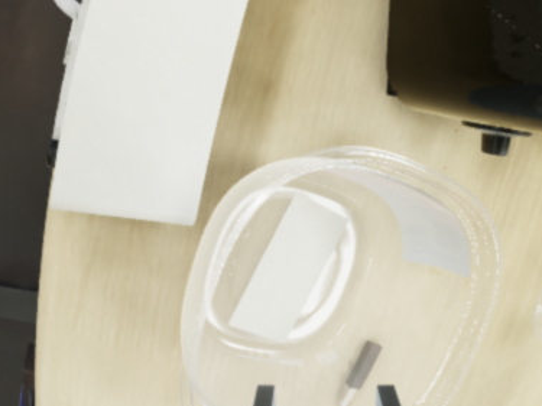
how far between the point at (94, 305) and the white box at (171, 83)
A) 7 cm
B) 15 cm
B
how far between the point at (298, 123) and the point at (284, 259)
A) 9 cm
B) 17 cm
A
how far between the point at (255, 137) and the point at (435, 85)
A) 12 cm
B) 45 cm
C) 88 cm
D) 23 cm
A
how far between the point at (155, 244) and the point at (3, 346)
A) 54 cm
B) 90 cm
B
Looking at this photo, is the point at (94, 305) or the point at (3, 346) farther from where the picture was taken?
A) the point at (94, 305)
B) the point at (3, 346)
B
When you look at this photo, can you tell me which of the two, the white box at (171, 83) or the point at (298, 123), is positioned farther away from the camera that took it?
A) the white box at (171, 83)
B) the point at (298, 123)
B
